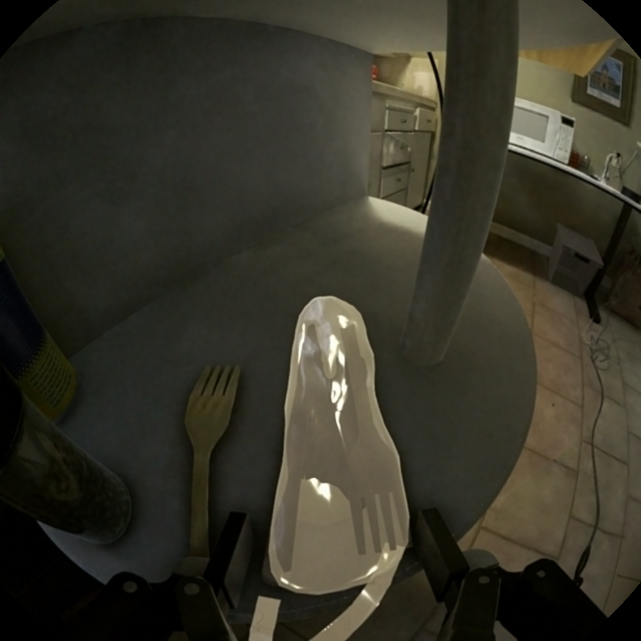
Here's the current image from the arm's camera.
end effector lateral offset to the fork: Left 5.9 cm.
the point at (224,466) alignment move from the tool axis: Left 5.3 cm, up 1.1 cm.
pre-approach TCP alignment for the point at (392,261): Right 6.4 cm, up 13.0 cm.
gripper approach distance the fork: 2.9 cm.
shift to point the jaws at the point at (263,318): Left 4.7 cm, up 7.9 cm.
